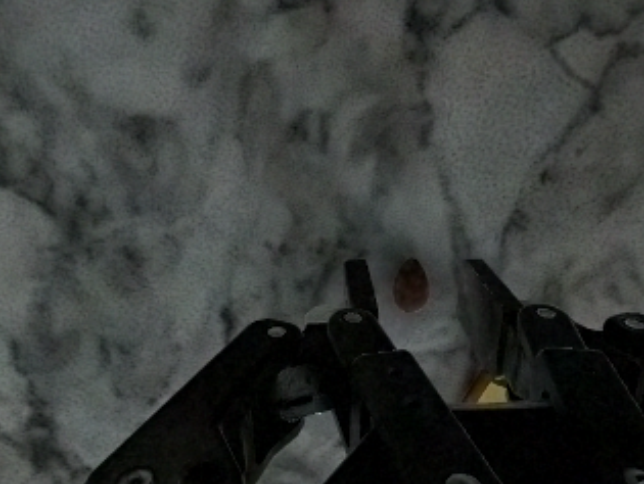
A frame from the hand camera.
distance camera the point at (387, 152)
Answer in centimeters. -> 16.7 cm.
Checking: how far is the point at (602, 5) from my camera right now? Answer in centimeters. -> 15.4 cm.
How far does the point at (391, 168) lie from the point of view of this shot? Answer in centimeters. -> 16.9 cm.
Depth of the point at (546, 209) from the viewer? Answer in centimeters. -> 17.5 cm.
